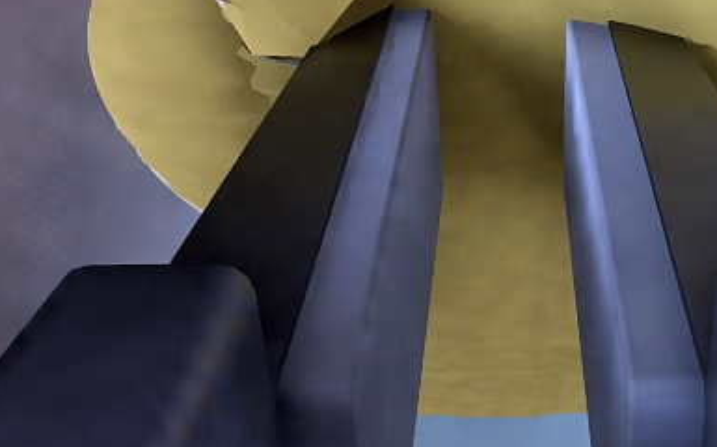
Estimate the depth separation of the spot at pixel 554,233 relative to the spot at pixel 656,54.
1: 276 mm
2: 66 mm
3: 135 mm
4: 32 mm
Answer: 4
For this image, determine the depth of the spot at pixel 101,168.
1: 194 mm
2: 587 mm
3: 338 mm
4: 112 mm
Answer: 3
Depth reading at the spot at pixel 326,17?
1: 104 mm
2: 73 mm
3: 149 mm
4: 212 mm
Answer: 2
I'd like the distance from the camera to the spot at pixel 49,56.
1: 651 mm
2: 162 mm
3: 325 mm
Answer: 3
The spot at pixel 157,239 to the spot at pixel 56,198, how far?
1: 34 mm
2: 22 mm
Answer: 1
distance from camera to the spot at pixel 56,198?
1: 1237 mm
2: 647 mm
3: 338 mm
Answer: 3
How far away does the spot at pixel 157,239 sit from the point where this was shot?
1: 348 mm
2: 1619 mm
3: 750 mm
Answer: 1
